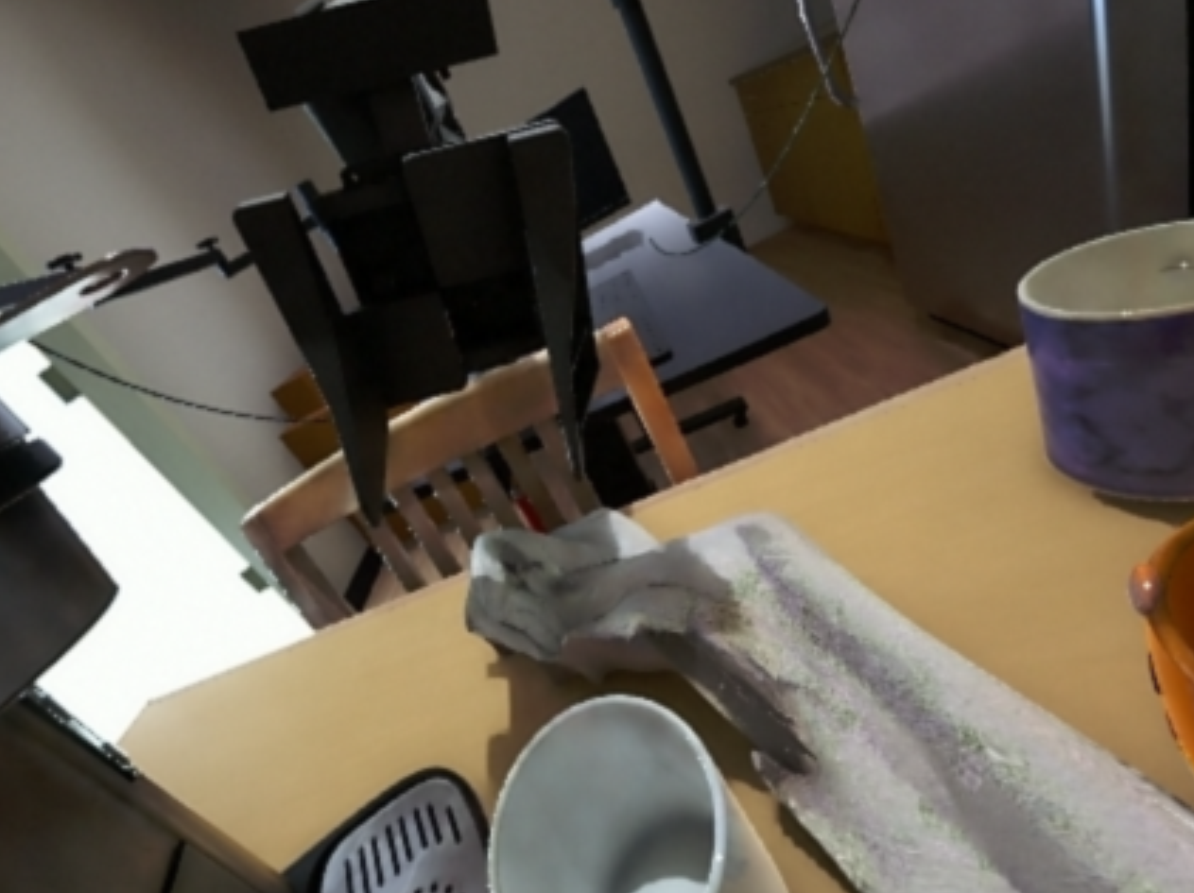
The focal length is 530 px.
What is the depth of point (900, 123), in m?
1.300
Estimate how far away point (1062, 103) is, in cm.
88.9
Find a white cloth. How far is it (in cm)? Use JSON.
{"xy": [1028, 832], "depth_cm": 15.2}
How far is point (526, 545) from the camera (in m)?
0.319
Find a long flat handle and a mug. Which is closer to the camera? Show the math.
Long flat handle: pixel (4, 335), depth ~ 11.5 cm
Mug: pixel (1186, 330), depth ~ 19.1 cm
Depths: 11.5 < 19.1
Answer: long flat handle
